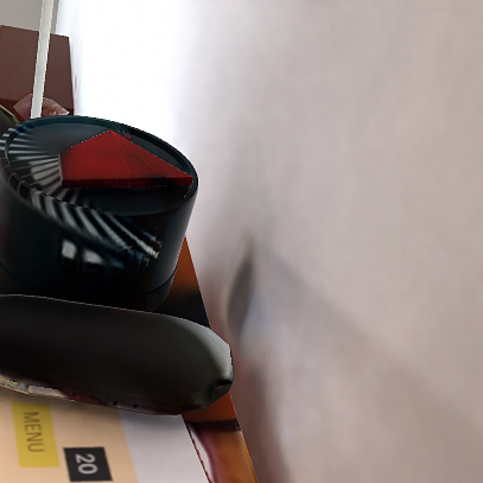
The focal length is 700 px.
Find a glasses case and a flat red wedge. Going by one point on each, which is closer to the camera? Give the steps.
Glasses case: pixel (115, 339), depth ≈ 36.1 cm
Flat red wedge: pixel (100, 169), depth ≈ 41.4 cm
Comparison: 36.1 < 41.4
Closer to the camera: glasses case
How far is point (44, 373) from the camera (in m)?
0.354
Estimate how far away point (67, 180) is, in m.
0.396
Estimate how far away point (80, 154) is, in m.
0.423
